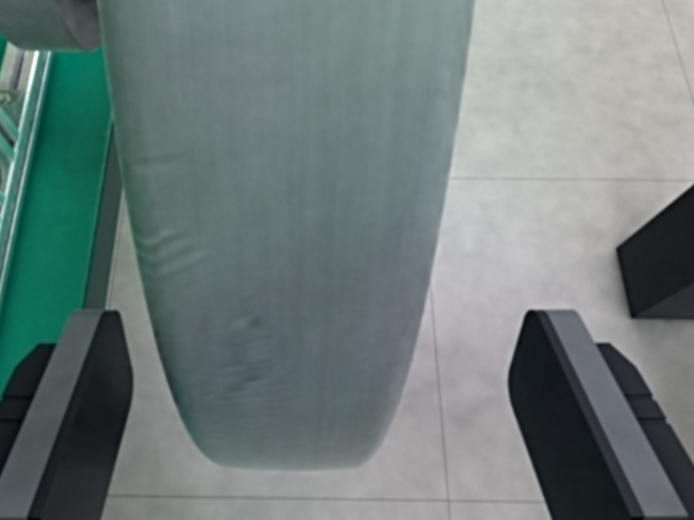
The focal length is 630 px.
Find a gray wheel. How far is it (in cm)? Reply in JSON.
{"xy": [313, 309], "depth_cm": 7.4}
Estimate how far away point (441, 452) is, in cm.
106.1
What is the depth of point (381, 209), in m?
0.065
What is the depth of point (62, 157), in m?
0.358
